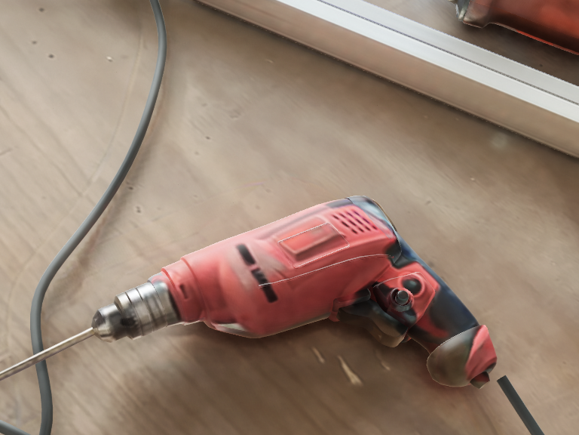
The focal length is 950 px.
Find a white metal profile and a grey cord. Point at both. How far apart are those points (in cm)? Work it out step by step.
White metal profile: pixel (513, 94), depth ~ 81.3 cm
Grey cord: pixel (134, 152), depth ~ 79.2 cm
Offset in the image plane ~ 32.6 cm
Depth offset = 81.3 - 79.2 = 2.1 cm
Distance = sqrt(offset in the image plane**2 + depth offset**2) = sqrt(32.6**2 + 2.1**2) = 32.7 cm
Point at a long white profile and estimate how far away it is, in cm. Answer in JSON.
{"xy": [405, 24], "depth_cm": 84.7}
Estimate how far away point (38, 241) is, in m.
0.751
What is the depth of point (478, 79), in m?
0.819
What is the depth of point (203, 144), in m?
0.814
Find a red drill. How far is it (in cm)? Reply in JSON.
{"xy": [327, 239], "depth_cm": 70.2}
